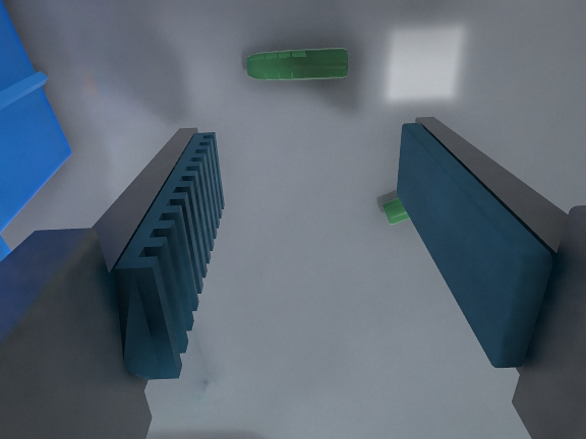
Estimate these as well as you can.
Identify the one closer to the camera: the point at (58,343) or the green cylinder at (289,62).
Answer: The point at (58,343), it seems.
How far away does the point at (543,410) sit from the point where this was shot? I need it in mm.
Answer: About 45 millimeters from the camera.
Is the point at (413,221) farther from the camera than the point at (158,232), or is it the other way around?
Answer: The farther one is the point at (413,221).
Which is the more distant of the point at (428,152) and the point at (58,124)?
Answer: That's the point at (58,124).
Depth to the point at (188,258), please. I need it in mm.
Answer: I'd say 58 millimeters.
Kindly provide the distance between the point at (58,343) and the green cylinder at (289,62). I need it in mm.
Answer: roughly 84 millimeters
